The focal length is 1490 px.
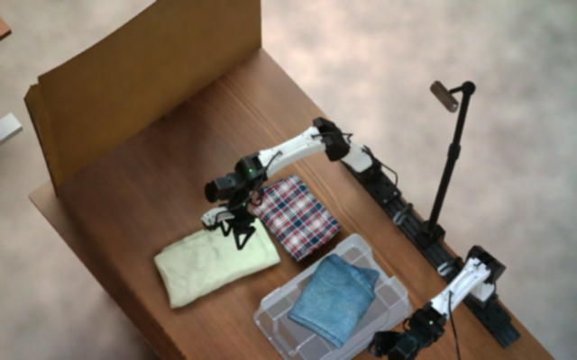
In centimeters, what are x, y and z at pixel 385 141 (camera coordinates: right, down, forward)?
(34.8, -13.8, 534.8)

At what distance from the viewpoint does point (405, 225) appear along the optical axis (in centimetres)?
438.7

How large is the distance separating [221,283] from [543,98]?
169.8 centimetres

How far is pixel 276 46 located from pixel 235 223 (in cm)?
157.8

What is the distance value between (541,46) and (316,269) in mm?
1775

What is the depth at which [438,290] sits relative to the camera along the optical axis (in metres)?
4.32

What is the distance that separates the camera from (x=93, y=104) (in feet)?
13.86

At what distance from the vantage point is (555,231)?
5.20 metres

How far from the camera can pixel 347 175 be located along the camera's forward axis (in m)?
4.47

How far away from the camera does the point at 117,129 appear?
14.541ft

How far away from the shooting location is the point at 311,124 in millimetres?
4546

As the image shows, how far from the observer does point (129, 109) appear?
438.5 cm

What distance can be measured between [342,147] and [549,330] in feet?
4.54

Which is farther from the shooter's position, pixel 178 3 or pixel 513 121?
pixel 513 121

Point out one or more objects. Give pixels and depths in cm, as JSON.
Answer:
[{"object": "blue folded cloth", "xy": [339, 311], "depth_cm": 411.0}]

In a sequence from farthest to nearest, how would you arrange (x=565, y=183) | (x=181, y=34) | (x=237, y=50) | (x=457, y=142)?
1. (x=565, y=183)
2. (x=237, y=50)
3. (x=181, y=34)
4. (x=457, y=142)

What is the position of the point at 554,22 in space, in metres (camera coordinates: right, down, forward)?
(0.995, -0.591, 5.560)

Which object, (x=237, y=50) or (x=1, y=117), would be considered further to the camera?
(x=1, y=117)
